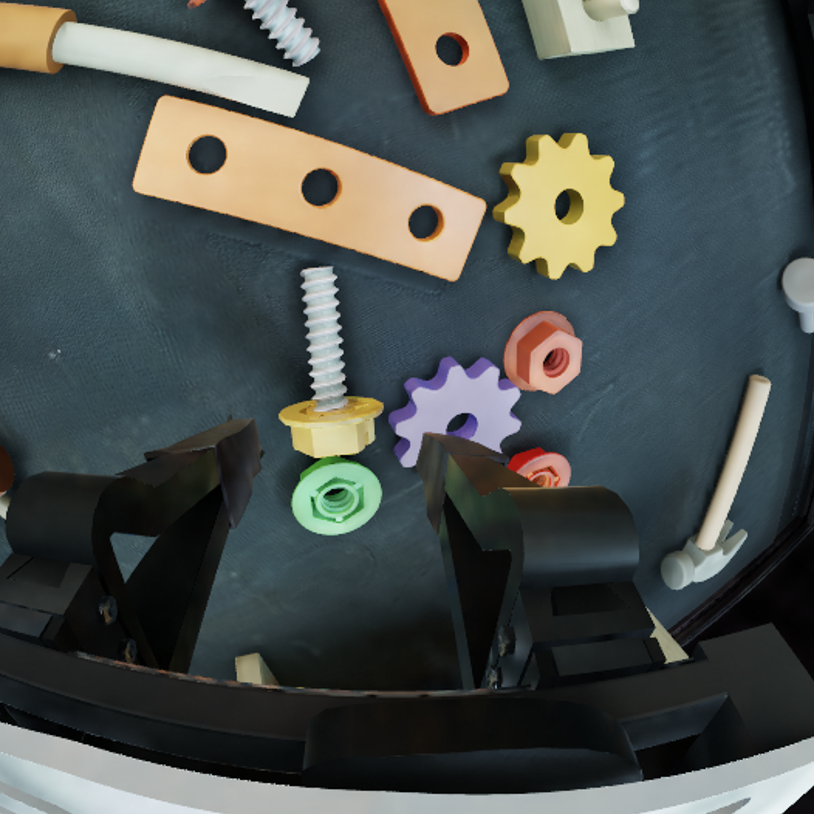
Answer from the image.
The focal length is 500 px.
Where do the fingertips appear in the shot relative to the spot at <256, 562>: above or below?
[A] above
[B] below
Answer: A
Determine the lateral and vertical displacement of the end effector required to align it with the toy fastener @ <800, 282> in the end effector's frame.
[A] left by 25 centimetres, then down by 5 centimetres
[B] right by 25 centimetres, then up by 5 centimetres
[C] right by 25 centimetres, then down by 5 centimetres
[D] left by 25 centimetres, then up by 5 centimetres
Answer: B
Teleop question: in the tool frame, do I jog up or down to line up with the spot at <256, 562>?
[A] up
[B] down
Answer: B
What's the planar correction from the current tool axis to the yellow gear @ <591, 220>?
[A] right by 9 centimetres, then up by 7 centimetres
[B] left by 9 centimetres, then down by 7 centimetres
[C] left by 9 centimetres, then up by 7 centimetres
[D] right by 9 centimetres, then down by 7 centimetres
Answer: A
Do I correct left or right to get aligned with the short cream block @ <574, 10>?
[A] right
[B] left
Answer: A
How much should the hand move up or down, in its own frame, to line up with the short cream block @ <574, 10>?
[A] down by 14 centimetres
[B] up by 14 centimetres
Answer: B
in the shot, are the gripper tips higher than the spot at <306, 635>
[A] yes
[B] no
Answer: A
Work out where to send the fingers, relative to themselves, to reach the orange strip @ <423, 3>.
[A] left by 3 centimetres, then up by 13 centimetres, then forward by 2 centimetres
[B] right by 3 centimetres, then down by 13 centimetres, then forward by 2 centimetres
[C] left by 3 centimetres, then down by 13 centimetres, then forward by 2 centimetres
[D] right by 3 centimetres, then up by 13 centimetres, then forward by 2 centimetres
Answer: D
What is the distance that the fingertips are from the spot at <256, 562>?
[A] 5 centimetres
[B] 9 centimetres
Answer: B
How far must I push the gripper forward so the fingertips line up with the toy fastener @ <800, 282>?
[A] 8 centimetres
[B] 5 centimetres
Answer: A
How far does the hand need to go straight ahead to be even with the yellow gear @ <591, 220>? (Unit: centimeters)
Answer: 4 centimetres
